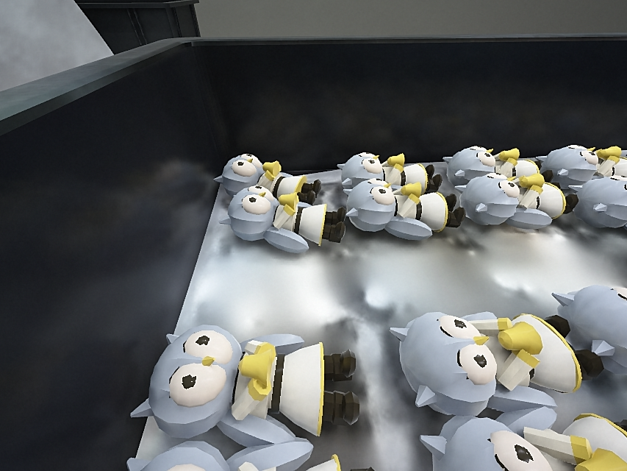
<question>Which one is more distant from the lens: the point at (270, 188) or the point at (185, 334)?</question>
<answer>point at (270, 188)</answer>
<question>Need depth of the point at (517, 413) from the camera. Measure in millimetres.</question>
<answer>74</answer>
<question>Along the viewing direction, how far away is the figurine seen at (456, 356), in millimetres?</question>
<answer>71</answer>
